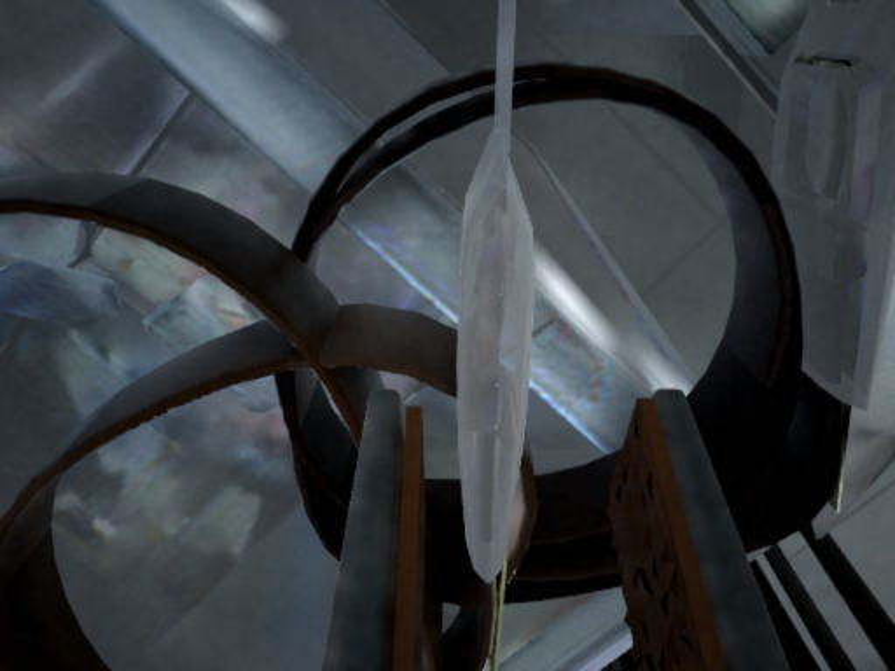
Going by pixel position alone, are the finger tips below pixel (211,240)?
Yes.
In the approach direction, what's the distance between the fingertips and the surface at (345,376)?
4.9 cm.
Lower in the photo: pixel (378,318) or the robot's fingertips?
The robot's fingertips.
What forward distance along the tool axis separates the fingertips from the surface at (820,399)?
7.0 cm.
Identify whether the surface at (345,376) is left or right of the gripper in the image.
Left.
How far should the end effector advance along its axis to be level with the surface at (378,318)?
6.8 cm.
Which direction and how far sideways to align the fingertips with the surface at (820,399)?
Right 9.2 cm.
